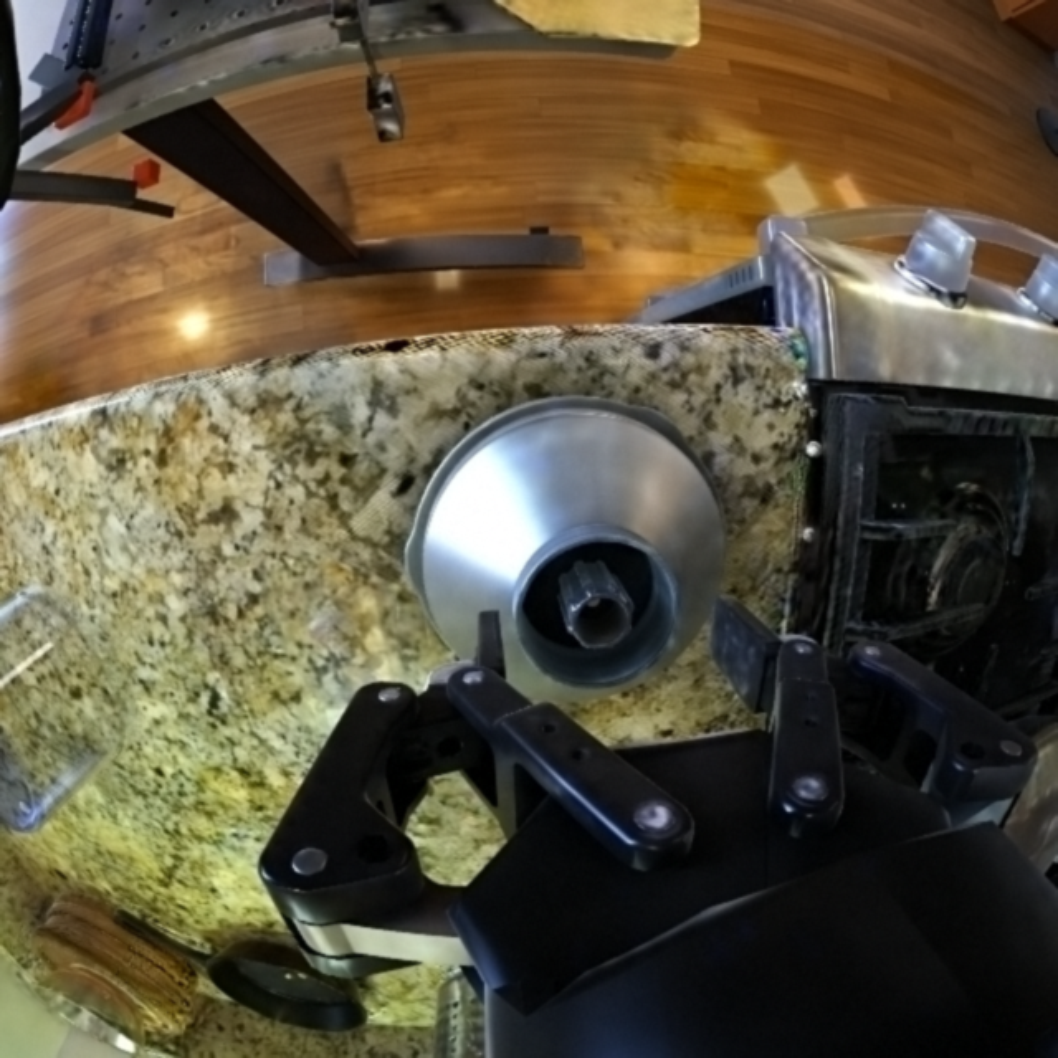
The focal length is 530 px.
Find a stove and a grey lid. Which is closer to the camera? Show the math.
Stove: pixel (838, 514), depth ≈ 23.4 cm
Grey lid: pixel (557, 501), depth ≈ 17.9 cm
Compare the depths: 17.9 < 23.4
Answer: grey lid
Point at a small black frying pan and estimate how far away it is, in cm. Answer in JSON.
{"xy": [238, 971], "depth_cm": 34.7}
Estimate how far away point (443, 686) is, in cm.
12.0
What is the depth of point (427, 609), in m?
0.226
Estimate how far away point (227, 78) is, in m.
0.200
